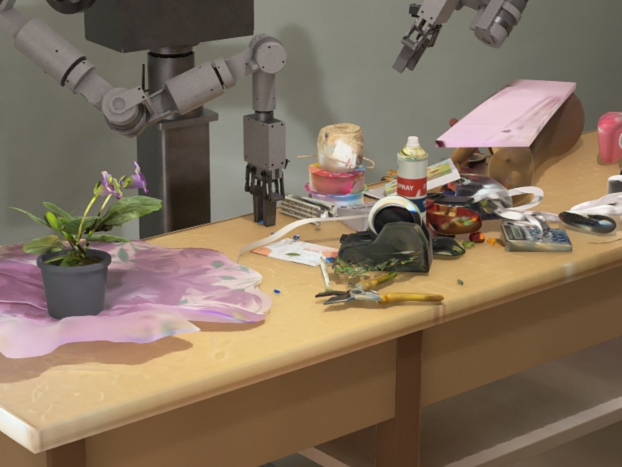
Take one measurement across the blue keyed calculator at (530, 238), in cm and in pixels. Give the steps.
Real size ≈ 13.3 cm
Opposite edges: (503, 238), (569, 238)
Size in the image = 569 - 503 = 66 px
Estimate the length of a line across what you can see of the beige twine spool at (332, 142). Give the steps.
Real size ≈ 9.8 cm
Opposite edges: (330, 125), (337, 171)
Size in the image = √((337 - 330)² + (171 - 125)²) = 47 px
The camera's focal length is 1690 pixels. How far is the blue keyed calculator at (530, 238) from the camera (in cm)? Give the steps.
Depth = focal length × real size / size in the image = 1690 × 13.3 / 66 = 340.6 cm
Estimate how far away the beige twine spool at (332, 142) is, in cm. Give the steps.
Depth = focal length × real size / size in the image = 1690 × 9.8 / 47 = 352.4 cm
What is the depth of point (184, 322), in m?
2.782
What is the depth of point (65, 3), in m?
3.362
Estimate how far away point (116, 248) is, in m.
3.231
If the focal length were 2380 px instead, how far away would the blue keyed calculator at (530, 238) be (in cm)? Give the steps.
Depth = focal length × real size / size in the image = 2380 × 13.3 / 66 = 479.6 cm
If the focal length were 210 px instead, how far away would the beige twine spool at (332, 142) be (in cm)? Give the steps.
Depth = focal length × real size / size in the image = 210 × 9.8 / 47 = 43.8 cm
